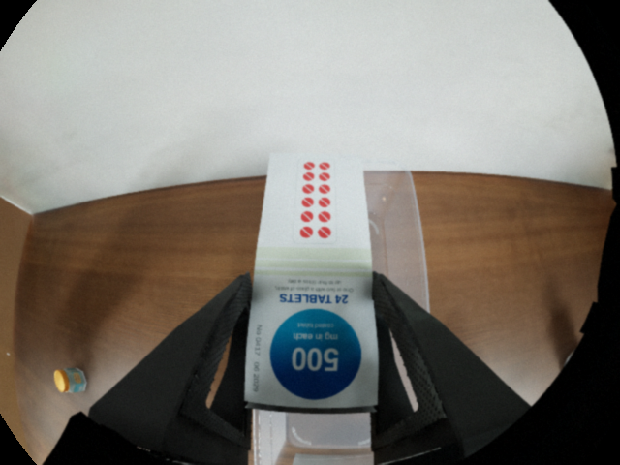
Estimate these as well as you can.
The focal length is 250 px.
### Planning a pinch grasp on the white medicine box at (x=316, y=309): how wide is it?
Looks like 47mm.

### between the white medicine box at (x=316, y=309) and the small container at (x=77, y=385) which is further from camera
The small container is the farther one.

